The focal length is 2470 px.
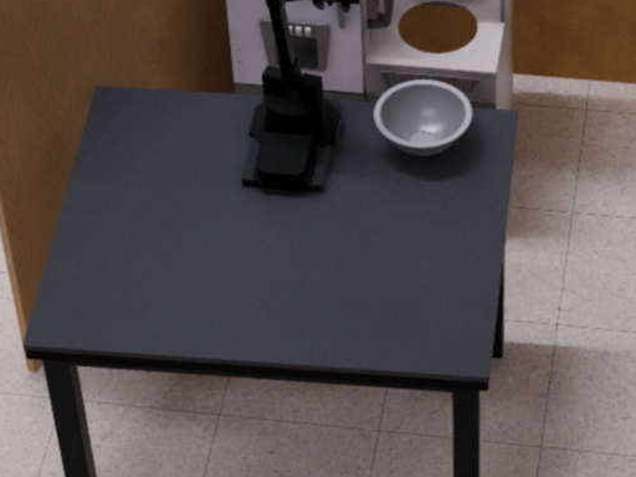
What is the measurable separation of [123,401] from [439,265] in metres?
0.870

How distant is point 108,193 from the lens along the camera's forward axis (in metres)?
4.261

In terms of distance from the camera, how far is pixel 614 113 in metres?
5.191

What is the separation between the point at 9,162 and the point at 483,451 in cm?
102.4

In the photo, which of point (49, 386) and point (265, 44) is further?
point (265, 44)

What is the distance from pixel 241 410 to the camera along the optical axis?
4682 millimetres

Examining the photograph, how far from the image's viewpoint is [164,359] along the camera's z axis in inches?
157.84

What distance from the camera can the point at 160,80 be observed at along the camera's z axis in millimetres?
4770

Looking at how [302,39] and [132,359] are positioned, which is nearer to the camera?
[132,359]

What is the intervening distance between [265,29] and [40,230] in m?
0.564

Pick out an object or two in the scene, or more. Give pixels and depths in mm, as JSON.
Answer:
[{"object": "gray bowl", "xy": [429, 129], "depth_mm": 4327}]

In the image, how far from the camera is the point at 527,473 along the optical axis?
14.915 ft

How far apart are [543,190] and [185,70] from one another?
78.2cm

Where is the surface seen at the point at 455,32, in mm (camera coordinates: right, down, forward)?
(291, -435, 5230)

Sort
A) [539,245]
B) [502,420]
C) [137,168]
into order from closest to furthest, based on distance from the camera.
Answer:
[137,168] → [502,420] → [539,245]

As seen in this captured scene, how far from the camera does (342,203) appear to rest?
13.843 ft

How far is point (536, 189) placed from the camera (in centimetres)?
504.8

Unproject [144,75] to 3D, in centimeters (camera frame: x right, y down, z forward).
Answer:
(-32.9, -31.0, 470.8)
